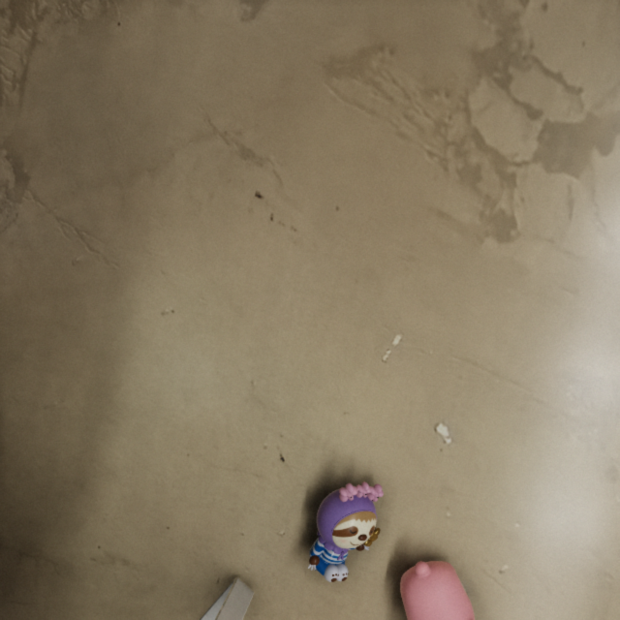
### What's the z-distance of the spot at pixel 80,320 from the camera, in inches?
about 14.2 in

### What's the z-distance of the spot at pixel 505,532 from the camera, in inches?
about 13.6 in

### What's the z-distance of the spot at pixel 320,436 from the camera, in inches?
about 13.8 in

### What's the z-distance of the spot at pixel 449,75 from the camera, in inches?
about 13.2 in

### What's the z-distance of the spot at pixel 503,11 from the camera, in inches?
about 13.1 in

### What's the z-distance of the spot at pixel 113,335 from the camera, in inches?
about 14.1 in

